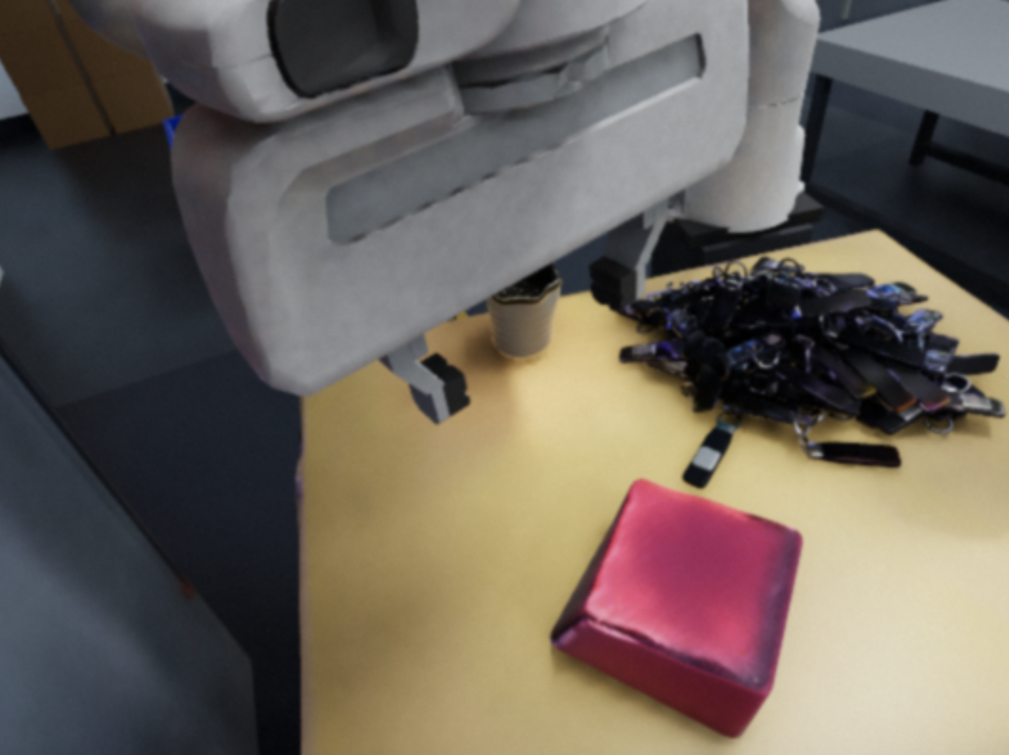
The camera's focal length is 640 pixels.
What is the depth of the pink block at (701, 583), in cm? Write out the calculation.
Actual size ≈ 13.1 cm
Endpoints: (643, 694), (739, 511)
Apparent size = √((739 − 643)² + (694 − 511)²) = 207 px
Depth = focal length × actual size ÷ apparent size = 640 × 13.1 ÷ 207 = 40.5 cm
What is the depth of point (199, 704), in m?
1.12
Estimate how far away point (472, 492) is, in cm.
52.8
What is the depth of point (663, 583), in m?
0.39
